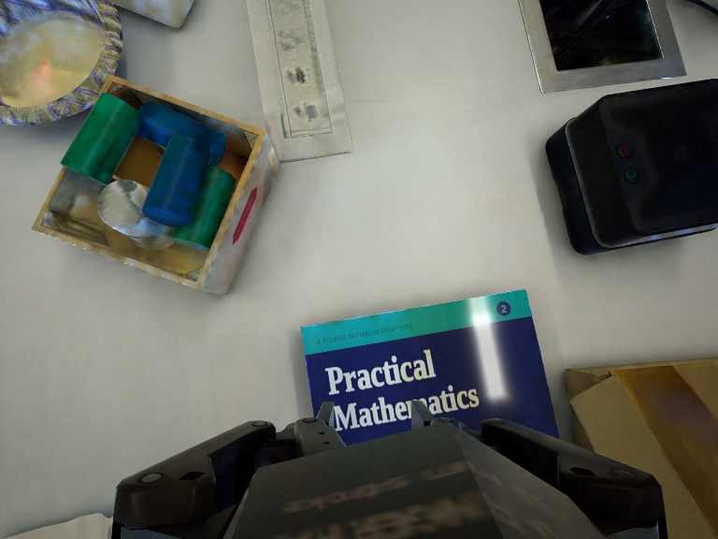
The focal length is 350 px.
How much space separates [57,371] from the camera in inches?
11.81

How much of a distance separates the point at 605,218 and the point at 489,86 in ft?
0.56

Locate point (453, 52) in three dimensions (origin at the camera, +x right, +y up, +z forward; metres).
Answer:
(0.097, 0.221, 0.357)

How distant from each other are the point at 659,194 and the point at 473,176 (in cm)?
14.4

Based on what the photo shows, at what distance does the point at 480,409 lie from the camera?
0.868ft

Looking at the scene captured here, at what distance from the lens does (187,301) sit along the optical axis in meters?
0.31

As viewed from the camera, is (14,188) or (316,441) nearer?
(316,441)

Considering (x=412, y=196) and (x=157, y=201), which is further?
(x=412, y=196)

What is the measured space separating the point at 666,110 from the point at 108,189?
431mm

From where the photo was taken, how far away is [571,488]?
88mm

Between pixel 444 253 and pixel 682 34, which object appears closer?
pixel 444 253

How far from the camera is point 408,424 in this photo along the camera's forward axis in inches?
10.33

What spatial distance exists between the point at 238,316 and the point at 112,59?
9.60 inches

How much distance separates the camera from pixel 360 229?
329mm

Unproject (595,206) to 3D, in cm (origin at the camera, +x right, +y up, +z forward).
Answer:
(20.1, 5.3, 29.7)

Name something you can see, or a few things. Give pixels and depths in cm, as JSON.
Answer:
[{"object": "black box", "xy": [649, 160], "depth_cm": 27.6}, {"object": "blue cylinder", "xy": [169, 196], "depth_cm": 23.6}, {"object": "green cylinder", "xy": [101, 147], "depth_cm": 24.9}]

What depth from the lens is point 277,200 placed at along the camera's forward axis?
329mm

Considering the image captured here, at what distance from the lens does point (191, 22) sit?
34.8 centimetres
